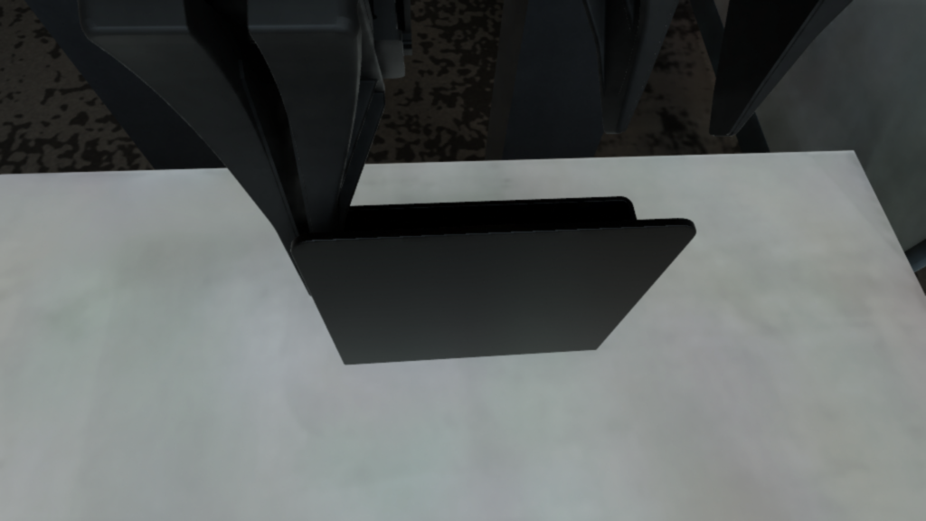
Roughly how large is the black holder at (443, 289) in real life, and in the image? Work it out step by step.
Physical span ≈ 12.4 cm
Edges: (307, 287), (668, 266)
Apparent span = √((668 - 307)² + (287 - 266)²) = 362 px
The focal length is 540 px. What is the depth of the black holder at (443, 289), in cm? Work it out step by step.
Distance from the camera = focal length × physical span / apparent span = 540 × 12.4 / 362 = 18.5 cm
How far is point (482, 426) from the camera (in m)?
0.32
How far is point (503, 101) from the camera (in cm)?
77.3
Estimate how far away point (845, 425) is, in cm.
32.4
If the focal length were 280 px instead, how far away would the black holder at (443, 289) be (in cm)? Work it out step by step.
Distance from the camera = focal length × physical span / apparent span = 280 × 12.4 / 362 = 9.6 cm
